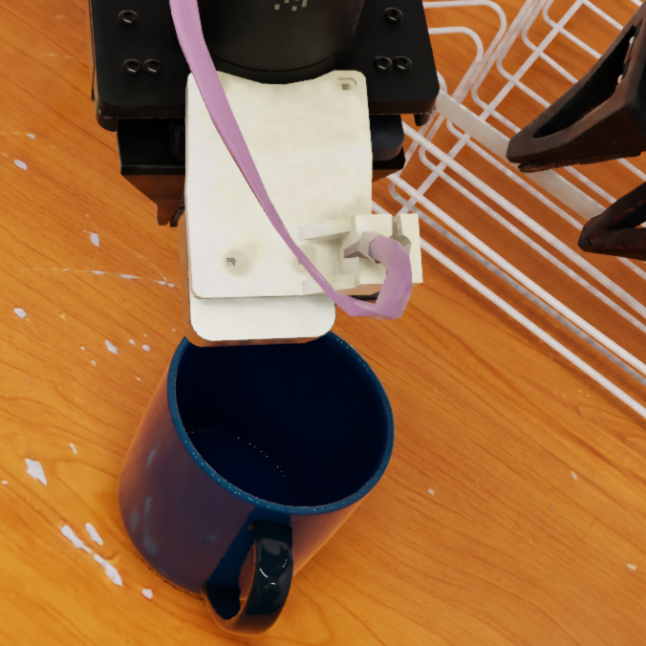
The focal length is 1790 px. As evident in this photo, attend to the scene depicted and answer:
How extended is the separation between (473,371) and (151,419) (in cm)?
20.8

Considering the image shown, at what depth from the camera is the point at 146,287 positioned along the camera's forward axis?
2.561 feet

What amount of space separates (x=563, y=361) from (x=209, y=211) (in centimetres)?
38.3

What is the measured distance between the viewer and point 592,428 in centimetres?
83.2

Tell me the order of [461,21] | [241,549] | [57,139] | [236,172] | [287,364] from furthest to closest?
[461,21]
[57,139]
[287,364]
[241,549]
[236,172]

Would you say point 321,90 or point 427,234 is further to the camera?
point 427,234

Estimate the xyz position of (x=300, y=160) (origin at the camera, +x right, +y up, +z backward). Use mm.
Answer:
(-6, 46, -504)

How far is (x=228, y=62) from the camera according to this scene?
1.679 ft

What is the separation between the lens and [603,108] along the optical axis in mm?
601

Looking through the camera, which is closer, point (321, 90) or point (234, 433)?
point (321, 90)

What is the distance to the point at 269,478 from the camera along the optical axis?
73.9 centimetres

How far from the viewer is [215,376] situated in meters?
0.71

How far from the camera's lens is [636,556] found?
2.619 feet

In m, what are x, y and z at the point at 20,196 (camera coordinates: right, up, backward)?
(-0.133, 0.056, -0.783)

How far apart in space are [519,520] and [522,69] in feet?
0.83

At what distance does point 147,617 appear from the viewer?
690mm

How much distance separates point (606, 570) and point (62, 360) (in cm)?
25.5
